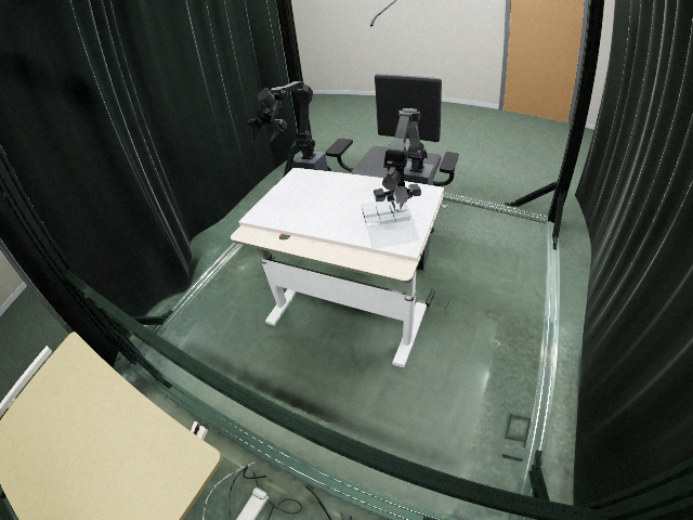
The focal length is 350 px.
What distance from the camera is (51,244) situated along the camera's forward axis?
1141 mm

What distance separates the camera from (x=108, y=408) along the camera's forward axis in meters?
0.768

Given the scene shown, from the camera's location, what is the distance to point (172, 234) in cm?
207.5

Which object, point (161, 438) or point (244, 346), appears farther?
point (244, 346)

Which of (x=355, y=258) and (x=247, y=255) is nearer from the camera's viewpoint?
(x=355, y=258)

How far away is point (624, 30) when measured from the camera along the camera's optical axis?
4.522 feet

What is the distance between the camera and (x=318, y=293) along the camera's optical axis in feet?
5.466

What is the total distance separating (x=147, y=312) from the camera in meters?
1.995

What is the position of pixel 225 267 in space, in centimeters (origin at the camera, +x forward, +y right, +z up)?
(223.7, -79.9, -4.7)

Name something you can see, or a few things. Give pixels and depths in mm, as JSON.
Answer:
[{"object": "clear divided plastic box", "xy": [399, 228], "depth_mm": 1322}]

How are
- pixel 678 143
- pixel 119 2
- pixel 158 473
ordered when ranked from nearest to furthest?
pixel 158 473, pixel 678 143, pixel 119 2

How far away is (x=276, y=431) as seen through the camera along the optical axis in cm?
141.5

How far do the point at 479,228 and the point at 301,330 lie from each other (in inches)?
53.94

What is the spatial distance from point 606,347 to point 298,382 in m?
1.415

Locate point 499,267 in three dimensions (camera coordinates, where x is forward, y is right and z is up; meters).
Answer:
(2.006, 0.933, -0.043)

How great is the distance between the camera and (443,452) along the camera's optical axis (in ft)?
4.193

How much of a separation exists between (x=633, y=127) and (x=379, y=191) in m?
1.533

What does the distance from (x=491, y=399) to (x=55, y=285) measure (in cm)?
215.3
